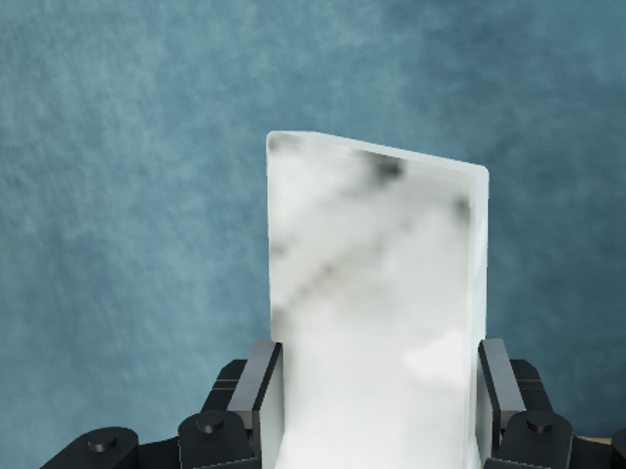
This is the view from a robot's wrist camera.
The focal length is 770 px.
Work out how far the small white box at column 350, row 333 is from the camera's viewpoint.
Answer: 17.7 centimetres
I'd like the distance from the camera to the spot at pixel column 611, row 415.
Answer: 33.4 centimetres
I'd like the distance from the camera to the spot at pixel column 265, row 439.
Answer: 16.2 centimetres
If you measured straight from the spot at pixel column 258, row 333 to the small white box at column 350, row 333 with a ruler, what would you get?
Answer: 22.8 centimetres
